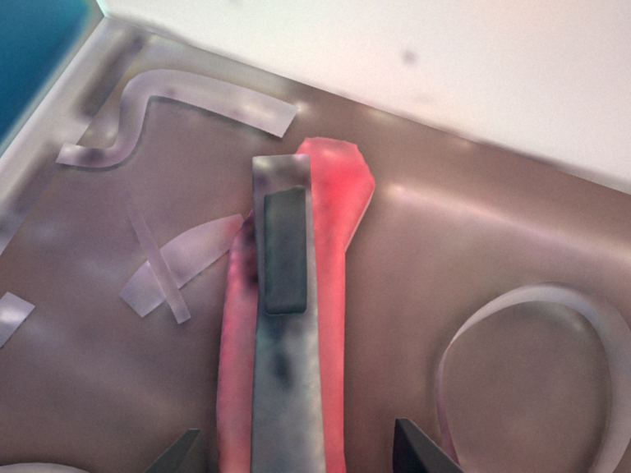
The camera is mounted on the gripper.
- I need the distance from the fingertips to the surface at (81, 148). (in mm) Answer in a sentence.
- I'd put it at 111 mm.
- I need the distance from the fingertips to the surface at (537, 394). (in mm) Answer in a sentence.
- I'd put it at 67 mm.
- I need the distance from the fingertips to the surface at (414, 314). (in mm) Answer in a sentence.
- I'd put it at 49 mm.
